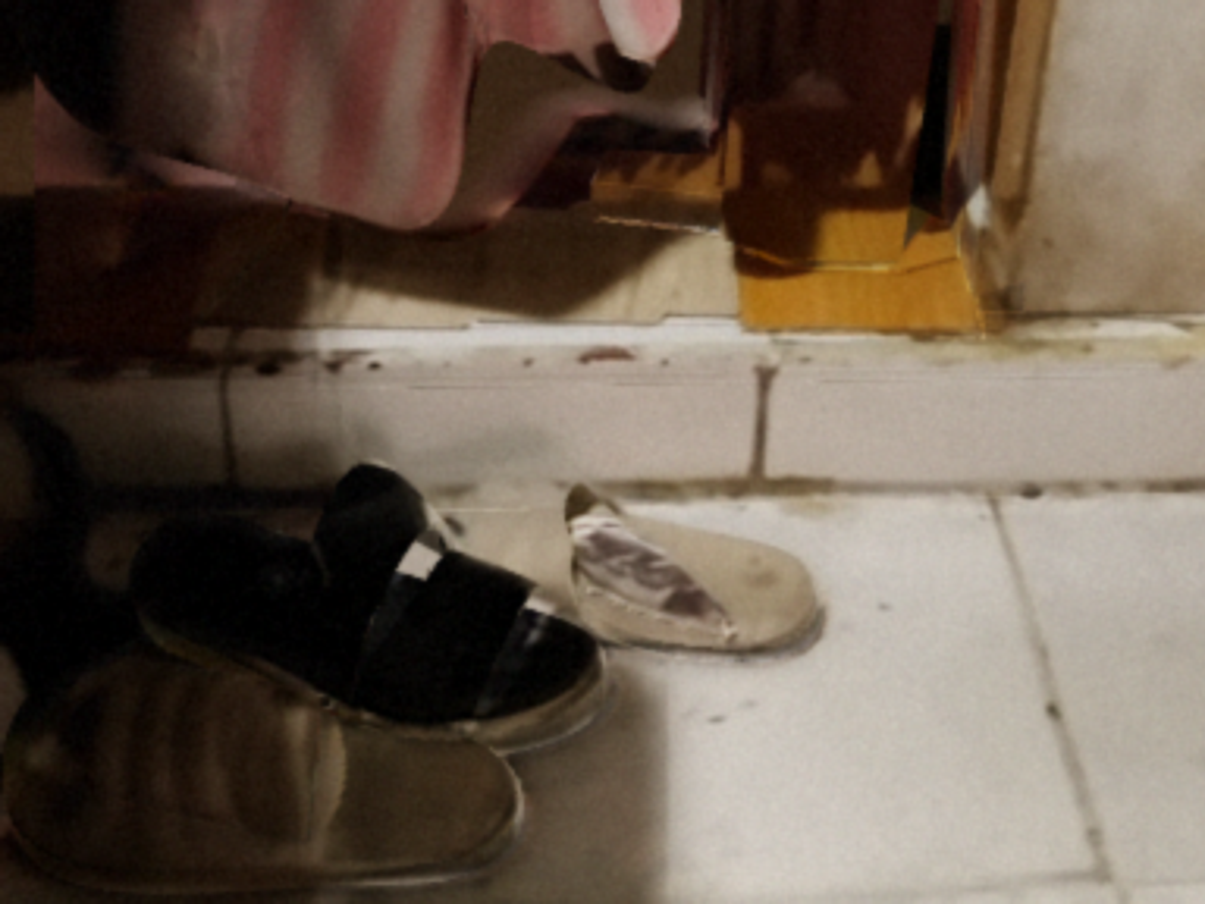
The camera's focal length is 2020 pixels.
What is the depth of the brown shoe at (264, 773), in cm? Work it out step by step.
Physical span ≈ 10.3 cm
Endpoints: (232, 891), (289, 687)
Apparent span = sqrt((289 - 232)^2 + (891 - 687)^2) = 212 px
Depth = focal length * physical span / apparent span = 2020 * 10.3 / 212 = 98.1 cm
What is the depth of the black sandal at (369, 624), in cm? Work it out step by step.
Physical span ≈ 12.2 cm
Endpoints: (336, 715), (418, 493)
Apparent span = sqrt((418 - 336)^2 + (715 - 493)^2) = 237 px
Depth = focal length * physical span / apparent span = 2020 * 12.2 / 237 = 104.0 cm
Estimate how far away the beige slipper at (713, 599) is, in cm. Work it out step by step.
Physical span ≈ 13.7 cm
Endpoints: (574, 553), (812, 632)
Apparent span = sqrt((812 - 574)^2 + (632 - 553)^2) = 251 px
Depth = focal length * physical span / apparent span = 2020 * 13.7 / 251 = 110.3 cm
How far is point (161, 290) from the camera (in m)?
1.145
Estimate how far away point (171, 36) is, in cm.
107.5
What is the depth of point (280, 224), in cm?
121.5
